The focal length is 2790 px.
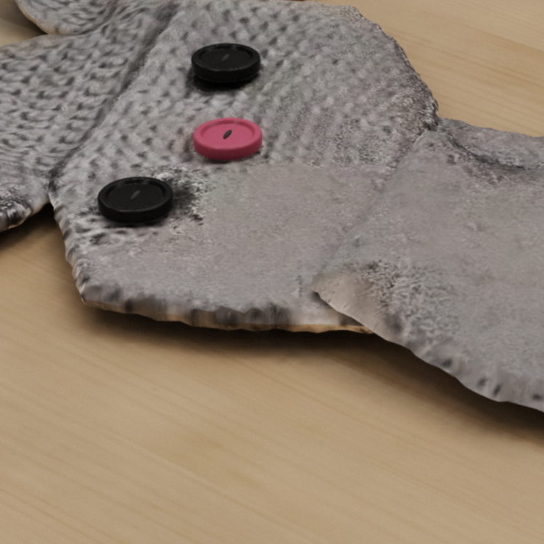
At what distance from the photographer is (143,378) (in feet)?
2.00

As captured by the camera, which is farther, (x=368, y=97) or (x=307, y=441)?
(x=368, y=97)

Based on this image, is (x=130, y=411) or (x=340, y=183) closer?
(x=130, y=411)

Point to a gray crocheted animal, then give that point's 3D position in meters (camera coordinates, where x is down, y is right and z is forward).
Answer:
(235, 227), at (-0.010, -0.008, 0.646)

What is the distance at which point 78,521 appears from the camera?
562mm

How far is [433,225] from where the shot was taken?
630 millimetres

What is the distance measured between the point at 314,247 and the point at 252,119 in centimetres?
6.7

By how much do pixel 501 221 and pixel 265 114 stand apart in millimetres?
88

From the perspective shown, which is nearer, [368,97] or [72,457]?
[72,457]

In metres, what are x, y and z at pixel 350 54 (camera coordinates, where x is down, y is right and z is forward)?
(-0.056, 0.020, 0.721)

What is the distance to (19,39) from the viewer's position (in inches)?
30.24

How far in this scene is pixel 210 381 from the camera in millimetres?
608

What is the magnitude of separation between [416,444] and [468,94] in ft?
0.56

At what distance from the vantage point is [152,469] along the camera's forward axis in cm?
57.8

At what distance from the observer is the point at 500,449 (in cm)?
58.2

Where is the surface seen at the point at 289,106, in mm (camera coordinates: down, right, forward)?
(-41, 4, 699)

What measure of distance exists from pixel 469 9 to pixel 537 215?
0.516 ft

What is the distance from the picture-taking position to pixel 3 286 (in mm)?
647
